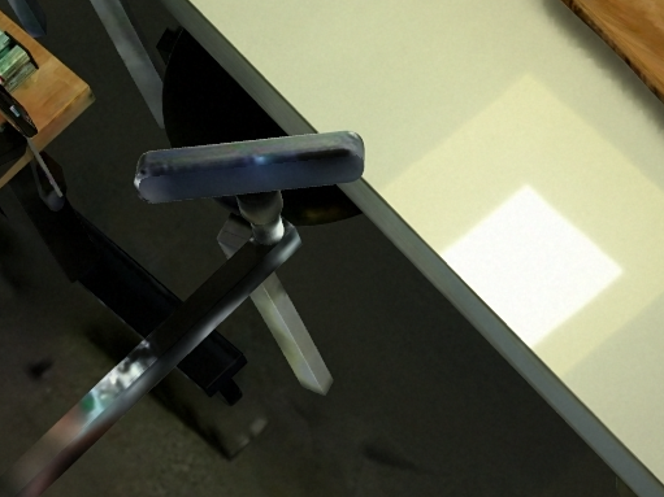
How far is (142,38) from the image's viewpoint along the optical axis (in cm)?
293.8

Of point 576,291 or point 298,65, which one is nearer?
point 576,291

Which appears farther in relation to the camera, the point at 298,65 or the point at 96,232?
the point at 96,232

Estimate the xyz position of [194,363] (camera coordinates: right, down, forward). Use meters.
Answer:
(-0.179, 0.150, 2.792)

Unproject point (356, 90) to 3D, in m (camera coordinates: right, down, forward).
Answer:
(0.024, -0.156, 2.112)

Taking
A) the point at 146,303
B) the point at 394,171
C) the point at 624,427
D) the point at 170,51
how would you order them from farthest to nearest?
the point at 146,303 → the point at 170,51 → the point at 394,171 → the point at 624,427

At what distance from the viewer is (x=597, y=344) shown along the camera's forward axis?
194.4 centimetres

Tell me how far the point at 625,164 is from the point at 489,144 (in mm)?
133

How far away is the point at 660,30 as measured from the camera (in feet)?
6.757

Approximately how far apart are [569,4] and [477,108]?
13.4cm

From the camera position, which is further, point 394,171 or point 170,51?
point 170,51

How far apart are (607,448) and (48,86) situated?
0.678 metres

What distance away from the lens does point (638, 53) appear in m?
2.009

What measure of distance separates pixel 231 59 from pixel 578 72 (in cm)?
37.4

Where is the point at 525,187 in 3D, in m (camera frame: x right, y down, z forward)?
(0.183, -0.058, 2.028)

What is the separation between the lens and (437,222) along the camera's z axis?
6.660 ft

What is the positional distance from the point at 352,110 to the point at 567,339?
328 millimetres

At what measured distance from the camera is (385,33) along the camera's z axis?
2134 mm

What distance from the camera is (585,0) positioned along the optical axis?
2.054 meters

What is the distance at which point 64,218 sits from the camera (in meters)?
2.765

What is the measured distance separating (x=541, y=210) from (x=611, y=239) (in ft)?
0.240

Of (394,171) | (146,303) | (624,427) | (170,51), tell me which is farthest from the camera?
(146,303)

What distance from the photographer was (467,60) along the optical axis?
6.895 ft
